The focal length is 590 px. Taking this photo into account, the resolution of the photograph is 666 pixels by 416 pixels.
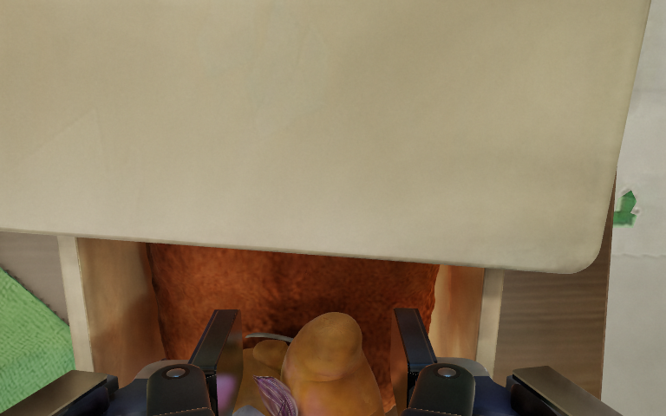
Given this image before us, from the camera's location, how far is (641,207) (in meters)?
0.967

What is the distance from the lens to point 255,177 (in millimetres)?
130

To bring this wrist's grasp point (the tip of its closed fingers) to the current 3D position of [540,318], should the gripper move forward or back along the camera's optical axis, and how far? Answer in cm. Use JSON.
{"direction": "forward", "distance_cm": 8.1}

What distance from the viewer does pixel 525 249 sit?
133mm

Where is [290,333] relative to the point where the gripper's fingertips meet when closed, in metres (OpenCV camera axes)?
(-0.009, 0.002, 0.017)

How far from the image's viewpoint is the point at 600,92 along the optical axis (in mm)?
125

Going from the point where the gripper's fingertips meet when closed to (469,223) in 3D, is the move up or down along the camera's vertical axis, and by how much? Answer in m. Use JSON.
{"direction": "up", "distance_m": 0.035}

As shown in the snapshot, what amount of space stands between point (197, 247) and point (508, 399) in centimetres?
10.0

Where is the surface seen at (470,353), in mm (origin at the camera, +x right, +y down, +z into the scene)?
(38, 40, 163)

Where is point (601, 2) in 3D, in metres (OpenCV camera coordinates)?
(0.055, -0.042, 0.120)

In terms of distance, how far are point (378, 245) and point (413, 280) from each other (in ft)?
0.193

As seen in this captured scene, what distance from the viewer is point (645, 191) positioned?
96.1 centimetres

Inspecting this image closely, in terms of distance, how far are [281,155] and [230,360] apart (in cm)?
5.8

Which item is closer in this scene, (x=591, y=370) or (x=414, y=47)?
(x=414, y=47)

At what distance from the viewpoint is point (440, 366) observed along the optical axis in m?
0.129

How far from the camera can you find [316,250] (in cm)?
13.4

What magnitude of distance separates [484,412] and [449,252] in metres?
0.035

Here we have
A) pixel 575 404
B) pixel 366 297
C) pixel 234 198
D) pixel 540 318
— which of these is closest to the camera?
pixel 575 404

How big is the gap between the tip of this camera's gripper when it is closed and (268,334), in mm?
23

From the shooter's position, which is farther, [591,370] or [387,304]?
[591,370]

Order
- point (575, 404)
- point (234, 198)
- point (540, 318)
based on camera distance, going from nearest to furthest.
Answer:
point (575, 404) → point (234, 198) → point (540, 318)

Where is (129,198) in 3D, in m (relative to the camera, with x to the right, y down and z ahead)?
(-0.045, -0.002, 0.132)

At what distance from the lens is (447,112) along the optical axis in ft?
0.414

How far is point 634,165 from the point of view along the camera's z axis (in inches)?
37.46

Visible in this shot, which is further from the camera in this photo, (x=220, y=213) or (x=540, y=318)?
(x=540, y=318)

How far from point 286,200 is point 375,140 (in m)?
0.024

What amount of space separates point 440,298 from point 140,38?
0.138m
